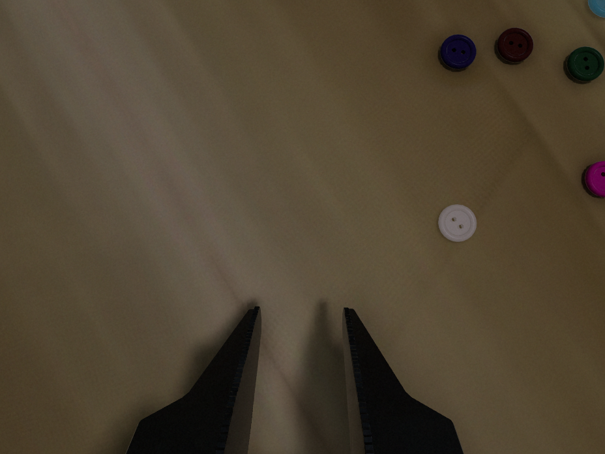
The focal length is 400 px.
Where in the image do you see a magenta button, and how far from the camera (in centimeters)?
(596, 175), 12.1 centimeters

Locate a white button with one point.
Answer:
[468,224]

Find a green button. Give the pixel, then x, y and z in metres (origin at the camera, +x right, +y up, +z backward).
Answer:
(587, 57), at (0.091, 0.054, -0.126)

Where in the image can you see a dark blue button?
[465,55]

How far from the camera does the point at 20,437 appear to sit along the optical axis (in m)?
0.116

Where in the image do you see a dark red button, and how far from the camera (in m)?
(519, 41), 0.127 m

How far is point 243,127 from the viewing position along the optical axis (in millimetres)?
127

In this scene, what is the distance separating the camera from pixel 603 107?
0.126m

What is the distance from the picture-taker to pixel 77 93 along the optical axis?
0.425ft

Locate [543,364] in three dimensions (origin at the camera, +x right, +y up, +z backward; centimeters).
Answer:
(7.2, -4.1, -11.6)

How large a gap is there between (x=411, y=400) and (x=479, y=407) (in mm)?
70

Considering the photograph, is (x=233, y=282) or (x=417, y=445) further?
(x=233, y=282)

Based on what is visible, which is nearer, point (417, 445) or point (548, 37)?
point (417, 445)

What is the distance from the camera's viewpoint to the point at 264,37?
131 mm

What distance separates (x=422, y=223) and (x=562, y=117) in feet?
0.189

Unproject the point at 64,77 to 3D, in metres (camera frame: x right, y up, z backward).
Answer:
(-0.077, 0.048, -0.130)

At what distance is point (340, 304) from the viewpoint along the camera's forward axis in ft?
0.392

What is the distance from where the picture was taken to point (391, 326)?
0.118 m

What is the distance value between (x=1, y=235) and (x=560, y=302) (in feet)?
0.562

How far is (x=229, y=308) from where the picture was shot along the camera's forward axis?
0.120 metres

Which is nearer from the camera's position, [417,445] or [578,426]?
[417,445]

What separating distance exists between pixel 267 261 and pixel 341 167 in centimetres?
3.7
